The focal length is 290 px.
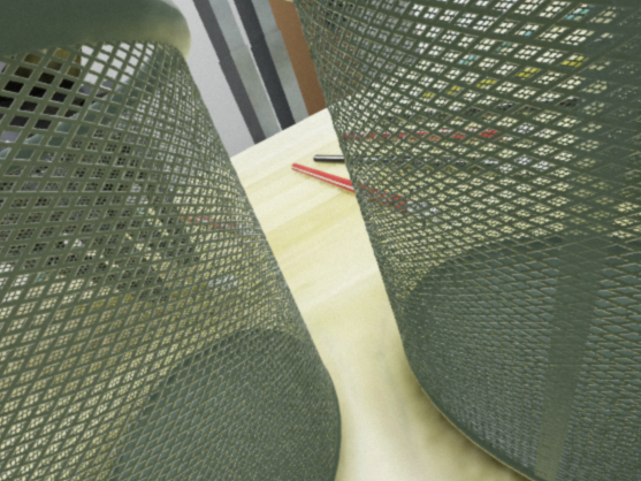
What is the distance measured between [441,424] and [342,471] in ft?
0.088

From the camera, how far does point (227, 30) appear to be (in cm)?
60.5

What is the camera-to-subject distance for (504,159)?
29 mm

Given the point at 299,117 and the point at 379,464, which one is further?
the point at 299,117

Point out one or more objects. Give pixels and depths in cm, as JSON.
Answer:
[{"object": "round mesh holder", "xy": [574, 387], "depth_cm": 4.1}, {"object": "red pencil", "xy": [313, 173], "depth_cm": 24.7}]

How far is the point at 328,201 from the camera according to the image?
0.667 feet

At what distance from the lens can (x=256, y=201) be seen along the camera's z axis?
10.13 inches

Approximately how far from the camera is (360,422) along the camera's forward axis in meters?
0.077

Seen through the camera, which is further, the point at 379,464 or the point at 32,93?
the point at 32,93

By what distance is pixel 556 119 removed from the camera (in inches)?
1.01

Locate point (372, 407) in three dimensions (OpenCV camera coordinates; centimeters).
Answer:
(1.3, 4.7, 8.0)

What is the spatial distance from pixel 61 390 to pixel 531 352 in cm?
9.7

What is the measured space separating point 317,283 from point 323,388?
0.215 feet

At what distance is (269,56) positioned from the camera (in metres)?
0.681

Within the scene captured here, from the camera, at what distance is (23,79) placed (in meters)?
0.018

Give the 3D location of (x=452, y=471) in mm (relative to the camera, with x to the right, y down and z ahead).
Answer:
(27, 50, 65)

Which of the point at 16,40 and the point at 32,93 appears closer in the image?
the point at 16,40
